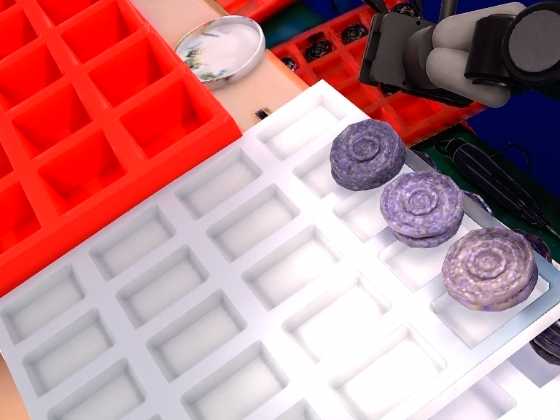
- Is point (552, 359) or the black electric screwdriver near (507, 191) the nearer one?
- Point (552, 359).
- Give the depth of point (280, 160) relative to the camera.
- 59.6 cm.
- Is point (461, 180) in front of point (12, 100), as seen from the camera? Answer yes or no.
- No.
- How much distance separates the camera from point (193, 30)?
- 83.5 cm.
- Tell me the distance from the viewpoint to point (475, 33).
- 68.1 cm.
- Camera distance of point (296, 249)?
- 54.6 cm.
